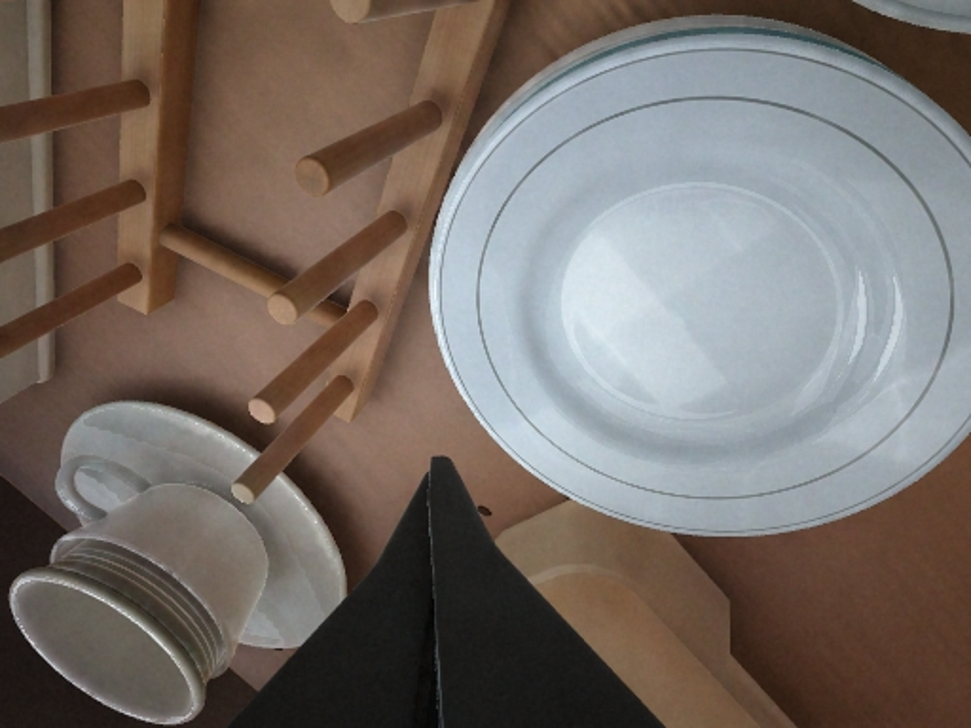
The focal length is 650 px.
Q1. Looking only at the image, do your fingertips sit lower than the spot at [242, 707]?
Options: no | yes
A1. no

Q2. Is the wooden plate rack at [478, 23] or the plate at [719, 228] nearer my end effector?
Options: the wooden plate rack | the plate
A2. the plate

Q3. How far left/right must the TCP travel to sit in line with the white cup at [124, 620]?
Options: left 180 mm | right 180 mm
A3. left 180 mm

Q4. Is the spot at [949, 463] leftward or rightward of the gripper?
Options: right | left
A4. right

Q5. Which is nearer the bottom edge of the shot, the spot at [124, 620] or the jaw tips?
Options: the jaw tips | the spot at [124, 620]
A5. the spot at [124, 620]

